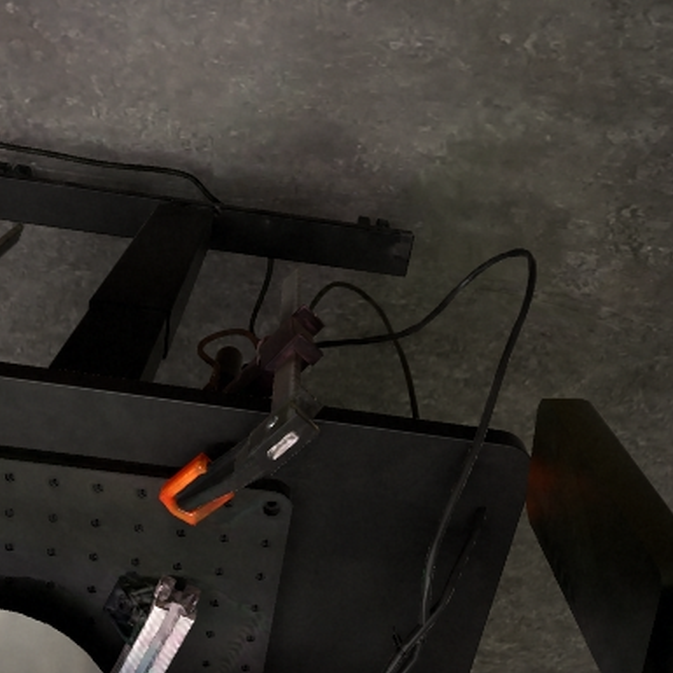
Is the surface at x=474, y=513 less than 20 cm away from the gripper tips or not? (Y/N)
N

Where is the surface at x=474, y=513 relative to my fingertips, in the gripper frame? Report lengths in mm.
117 mm right; 226 mm down; 260 mm forward

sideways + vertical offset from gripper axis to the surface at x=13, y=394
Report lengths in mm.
153 mm left; 146 mm down

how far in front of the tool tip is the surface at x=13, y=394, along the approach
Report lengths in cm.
about 26 cm

